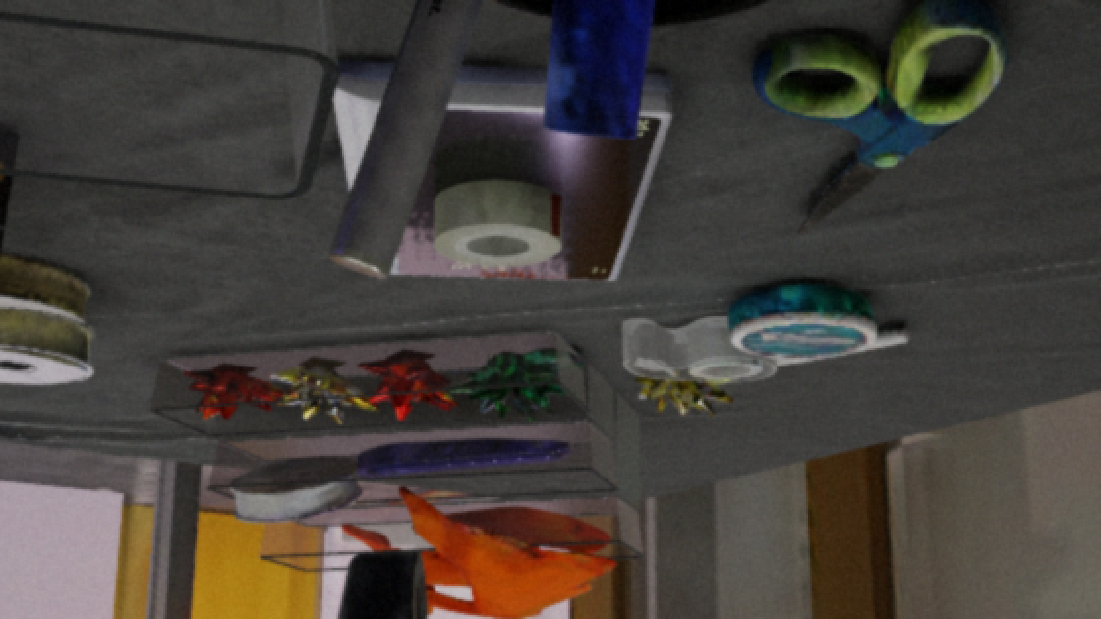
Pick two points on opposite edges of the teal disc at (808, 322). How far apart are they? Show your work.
Physical size ≈ 7.6 cm
Edge pixels: (727, 322), (874, 322)
Size in the image = 874 - 727 = 147 px
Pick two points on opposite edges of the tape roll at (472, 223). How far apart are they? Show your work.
Physical size ≈ 5.1 cm
Edge pixels: (434, 223), (562, 223)
Size in the image = 562 - 434 = 128 px
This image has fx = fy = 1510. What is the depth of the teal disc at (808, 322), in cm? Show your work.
Distance from the camera = focal length * physical size / size in the image = 1510 * 7.6 / 147 = 78.1 cm
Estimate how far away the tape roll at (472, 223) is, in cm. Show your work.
Distance from the camera = focal length * physical size / size in the image = 1510 * 5.1 / 128 = 60.2 cm
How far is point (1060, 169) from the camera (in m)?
0.63
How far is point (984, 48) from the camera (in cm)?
52.5
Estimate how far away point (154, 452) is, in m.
1.20
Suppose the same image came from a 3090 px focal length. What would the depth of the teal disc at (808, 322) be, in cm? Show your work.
Distance from the camera = focal length * physical size / size in the image = 3090 * 7.6 / 147 = 159.8 cm
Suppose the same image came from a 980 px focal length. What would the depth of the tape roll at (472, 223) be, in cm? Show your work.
Distance from the camera = focal length * physical size / size in the image = 980 * 5.1 / 128 = 39.0 cm
